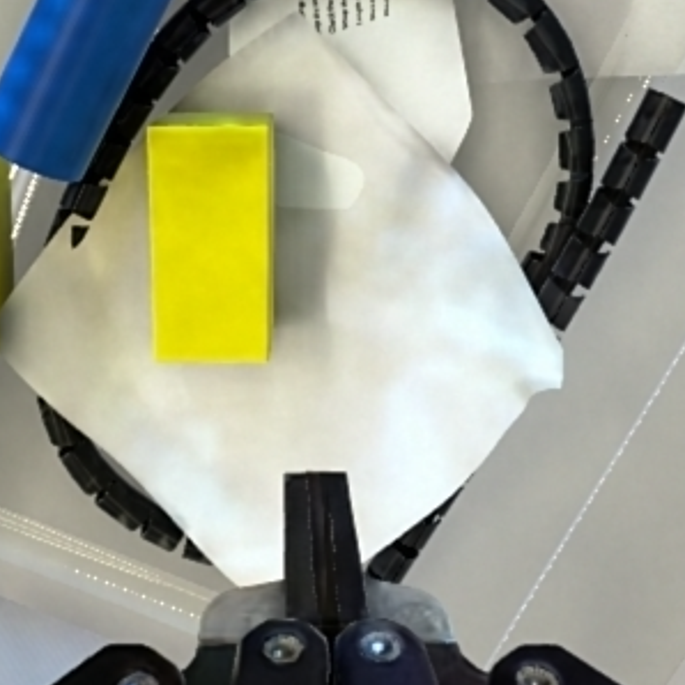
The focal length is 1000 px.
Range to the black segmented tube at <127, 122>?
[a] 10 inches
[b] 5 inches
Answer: a
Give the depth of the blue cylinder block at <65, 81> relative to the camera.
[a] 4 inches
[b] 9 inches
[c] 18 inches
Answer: b
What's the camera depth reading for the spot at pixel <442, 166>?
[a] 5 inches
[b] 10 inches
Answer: b
